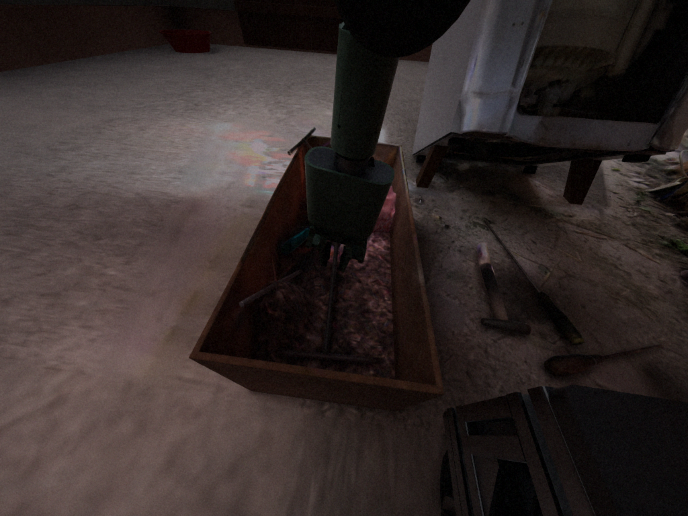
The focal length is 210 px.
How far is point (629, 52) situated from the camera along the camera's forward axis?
54.9 cm

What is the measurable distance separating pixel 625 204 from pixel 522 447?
4.406ft

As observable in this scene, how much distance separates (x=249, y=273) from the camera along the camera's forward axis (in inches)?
13.01

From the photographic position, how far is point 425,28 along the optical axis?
0.274ft

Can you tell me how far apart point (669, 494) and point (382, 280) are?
0.404m

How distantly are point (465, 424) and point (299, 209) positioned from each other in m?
0.566

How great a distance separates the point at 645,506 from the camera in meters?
0.074

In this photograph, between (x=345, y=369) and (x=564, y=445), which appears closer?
(x=564, y=445)

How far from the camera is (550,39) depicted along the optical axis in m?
0.543

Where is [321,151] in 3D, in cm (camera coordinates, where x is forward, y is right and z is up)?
(24.0, -2.5, 12.1)

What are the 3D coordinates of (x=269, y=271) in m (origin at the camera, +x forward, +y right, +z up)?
(0.411, -0.145, -0.025)

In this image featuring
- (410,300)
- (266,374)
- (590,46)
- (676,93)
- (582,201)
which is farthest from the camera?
(582,201)

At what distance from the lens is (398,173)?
0.552m

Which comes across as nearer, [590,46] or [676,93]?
[676,93]

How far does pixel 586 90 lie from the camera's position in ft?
2.394

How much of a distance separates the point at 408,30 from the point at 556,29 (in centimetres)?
83.7

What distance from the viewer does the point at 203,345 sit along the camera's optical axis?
0.235m
